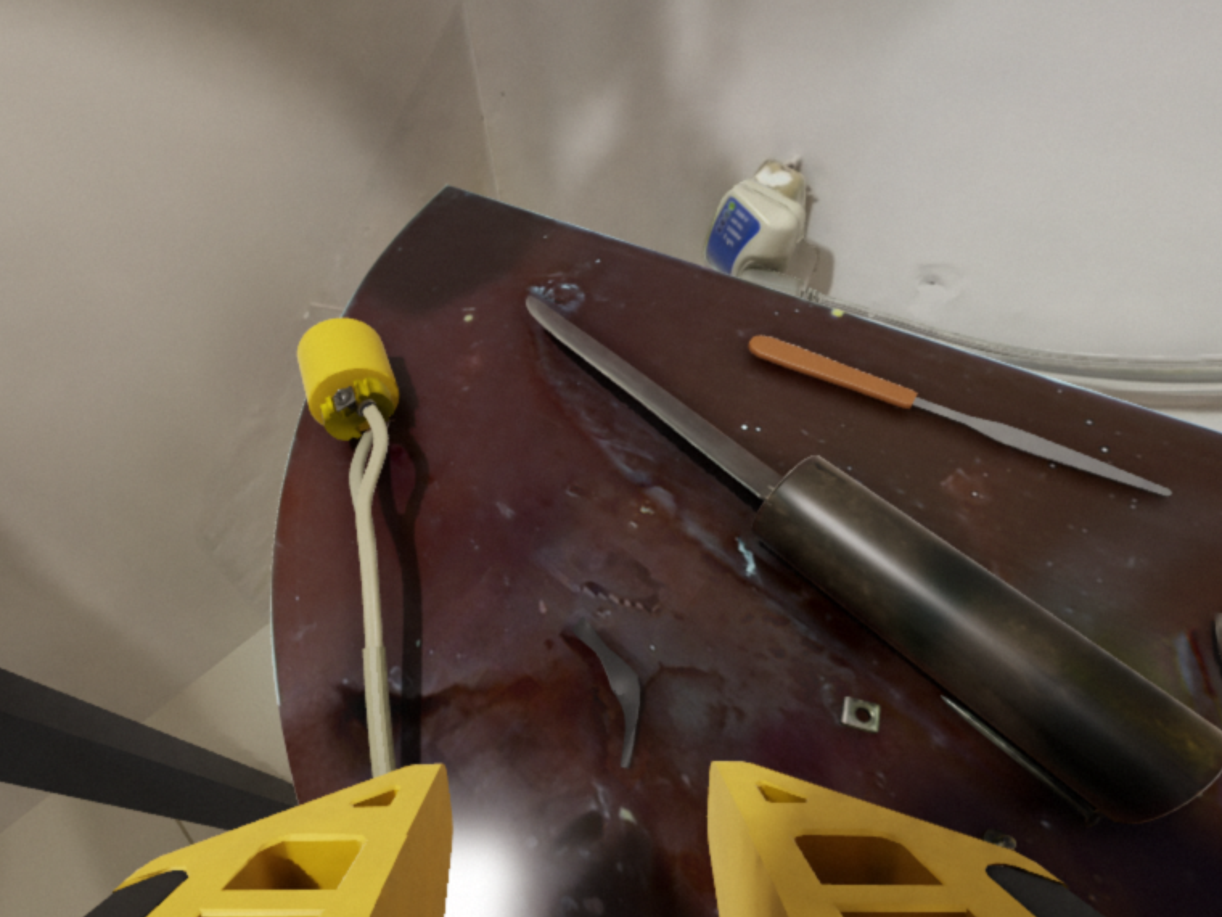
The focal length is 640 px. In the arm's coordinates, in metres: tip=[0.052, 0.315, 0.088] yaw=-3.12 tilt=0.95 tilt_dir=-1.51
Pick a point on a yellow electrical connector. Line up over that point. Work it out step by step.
Yellow electrical connector: pixel (340, 354)
Where the gripper would land: (599, 841)
Error right in the image ≈ -0.082 m
Error up in the image ≈ 0.146 m
Image right, in the arm's axes = (cos(yaw), sin(yaw)) = (cos(-3.12), sin(-3.12)) = (-1.000, -0.022)
Image up, in the arm's axes = (-sin(yaw), cos(yaw)) = (0.022, -1.000)
Move = error right × image right + error up × image up = -0.082 × (-1.000, -0.022) + 0.146 × (0.022, -1.000) = (0.085, -0.144) m
Goal = tip + move = (0.052, 0.315) + (0.085, -0.144) = (0.137, 0.171) m
Distance to move = √(0.085² + (-0.144)²) = 0.167 m
Lined up before the move (within 0.02 m)? 0.167 ≥ 0.02, so no
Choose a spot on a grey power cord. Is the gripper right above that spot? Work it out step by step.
Grey power cord: pixel (1180, 361)
Where the gripper would land: (599, 841)
Error right in the image ≈ 0.296 m
Error up in the image ≈ 0.219 m
Image right, in the arm's axes = (cos(yaw), sin(yaw)) = (cos(-3.12), sin(-3.12)) = (-1.000, -0.022)
Image up, in the arm's axes = (-sin(yaw), cos(yaw)) = (0.022, -1.000)
Move = error right × image right + error up × image up = 0.296 × (-1.000, -0.022) + 0.219 × (0.022, -1.000) = (-0.291, -0.226) m
Goal = tip + move = (0.052, 0.315) + (-0.291, -0.226) = (-0.239, 0.089) m
Distance to move = √((-0.291)² + (-0.226)²) = 0.368 m
Lined up (within 0.02 m)? 0.368 ≥ 0.02, so no
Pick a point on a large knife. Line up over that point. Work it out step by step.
Large knife: pixel (861, 551)
Where the gripper would land: (599, 841)
Error right in the image ≈ 0.070 m
Error up in the image ≈ 0.064 m
Image right, in the arm's axes = (cos(yaw), sin(yaw)) = (cos(-3.12), sin(-3.12)) = (-1.000, -0.022)
Image up, in the arm's axes = (-sin(yaw), cos(yaw)) = (0.022, -1.000)
Move = error right × image right + error up × image up = 0.070 × (-1.000, -0.022) + 0.064 × (0.022, -1.000) = (-0.069, -0.066) m
Goal = tip + move = (0.052, 0.315) + (-0.069, -0.066) = (-0.017, 0.249) m
Distance to move = √((-0.069)² + (-0.066)²) = 0.095 m
Lined up before the move (within 0.02 m)? 0.095 ≥ 0.02, so no
